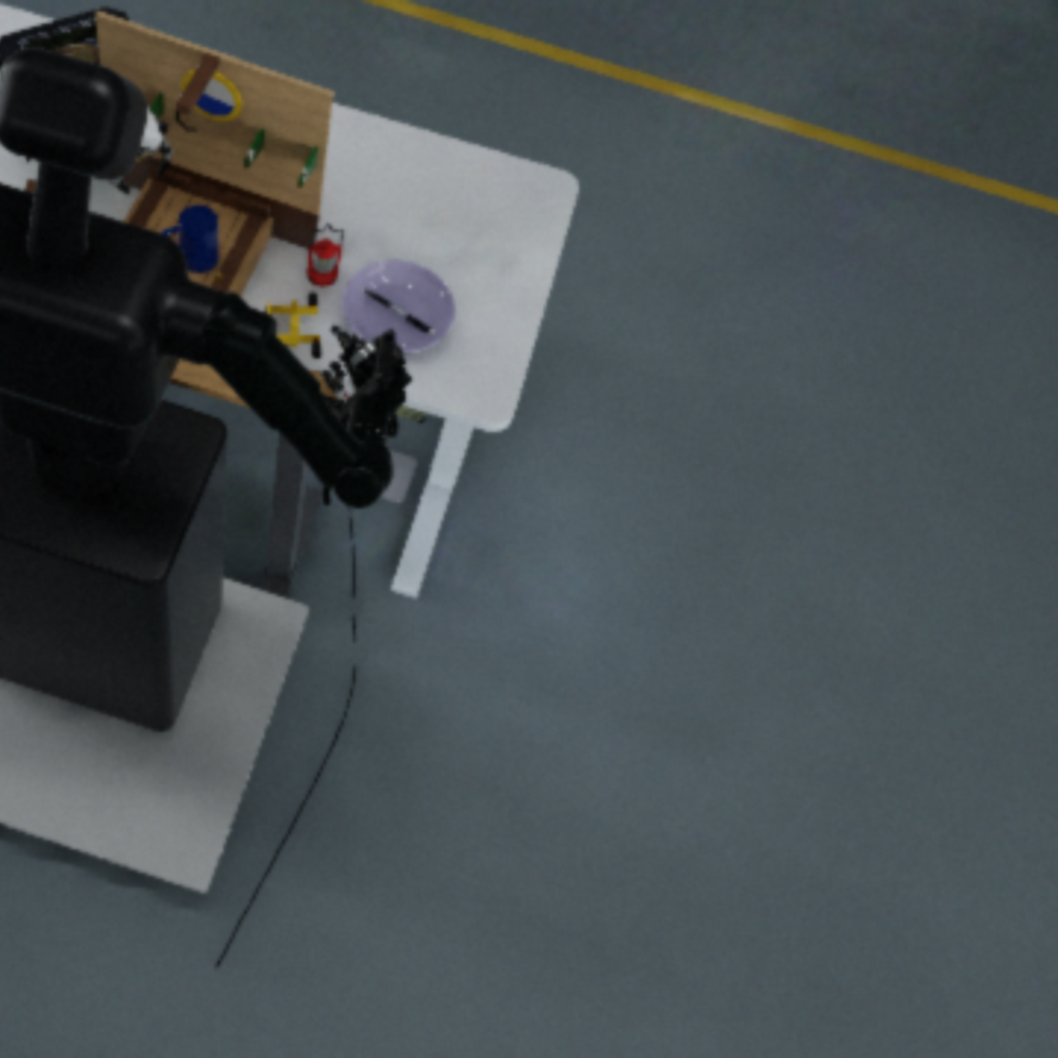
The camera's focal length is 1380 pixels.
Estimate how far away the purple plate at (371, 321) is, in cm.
241.2
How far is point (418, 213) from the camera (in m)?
2.527
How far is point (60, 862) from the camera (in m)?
2.638
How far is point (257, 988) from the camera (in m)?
2.566
